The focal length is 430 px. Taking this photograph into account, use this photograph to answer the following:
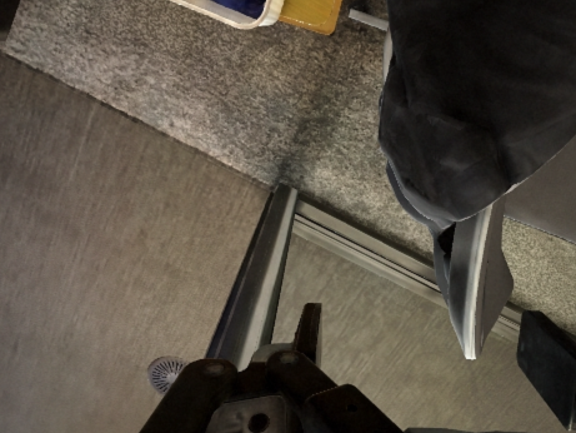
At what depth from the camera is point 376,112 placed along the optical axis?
130.8 centimetres

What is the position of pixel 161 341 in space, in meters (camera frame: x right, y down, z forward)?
(-0.478, 0.476, 1.711)

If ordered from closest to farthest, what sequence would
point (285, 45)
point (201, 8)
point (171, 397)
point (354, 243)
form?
point (171, 397) → point (201, 8) → point (285, 45) → point (354, 243)

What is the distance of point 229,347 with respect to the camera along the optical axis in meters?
0.68

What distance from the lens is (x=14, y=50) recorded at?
4.416 ft

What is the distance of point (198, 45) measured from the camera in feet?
4.23

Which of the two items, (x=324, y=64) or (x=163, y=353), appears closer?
(x=324, y=64)

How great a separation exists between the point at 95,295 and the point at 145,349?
0.28 m

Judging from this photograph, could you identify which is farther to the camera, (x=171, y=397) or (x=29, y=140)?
(x=29, y=140)

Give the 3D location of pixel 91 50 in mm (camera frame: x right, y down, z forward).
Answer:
(-569, -485, 1324)

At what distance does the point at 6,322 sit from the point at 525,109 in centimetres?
199.2

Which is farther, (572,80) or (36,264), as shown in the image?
(36,264)

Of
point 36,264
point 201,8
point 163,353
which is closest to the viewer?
point 201,8

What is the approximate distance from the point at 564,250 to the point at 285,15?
1.32m

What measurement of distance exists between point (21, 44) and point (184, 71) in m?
0.47

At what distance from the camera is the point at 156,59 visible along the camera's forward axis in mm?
1315

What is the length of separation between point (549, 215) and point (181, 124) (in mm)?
1091

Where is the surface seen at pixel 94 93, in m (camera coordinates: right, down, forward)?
(-0.582, -0.374, 1.371)

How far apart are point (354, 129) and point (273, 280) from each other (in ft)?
2.12

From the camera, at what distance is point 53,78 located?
1.37 metres

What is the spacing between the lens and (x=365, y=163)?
1.37 meters

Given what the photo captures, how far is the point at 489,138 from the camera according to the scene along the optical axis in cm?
17.7

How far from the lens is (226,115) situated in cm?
135.8
